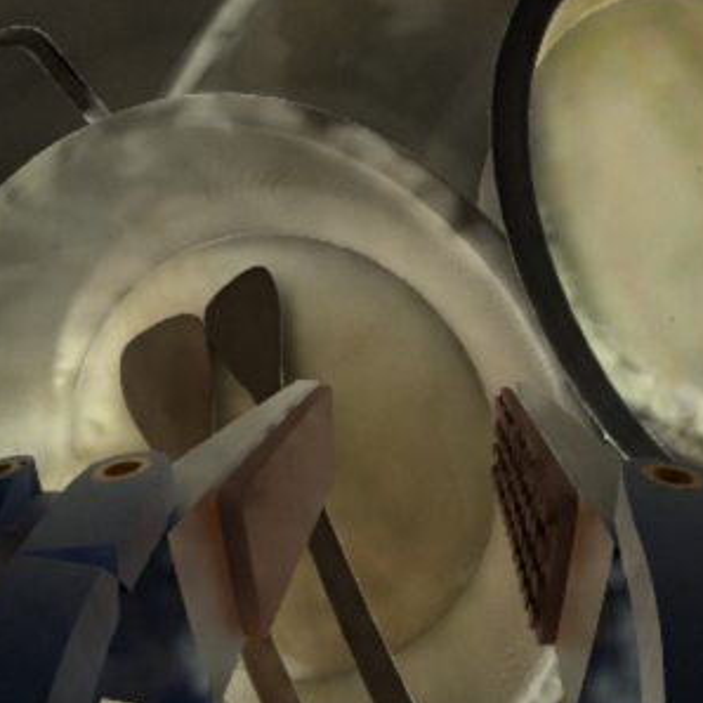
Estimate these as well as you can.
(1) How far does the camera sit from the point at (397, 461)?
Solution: Around 8.8 inches.
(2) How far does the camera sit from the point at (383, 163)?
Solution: Around 4.9 inches.
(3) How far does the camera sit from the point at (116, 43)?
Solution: Around 7.7 inches.
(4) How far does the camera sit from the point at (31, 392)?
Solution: Around 8.6 inches.
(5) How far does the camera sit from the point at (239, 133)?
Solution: Around 5.4 inches.
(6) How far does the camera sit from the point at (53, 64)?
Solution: Around 4.8 inches.
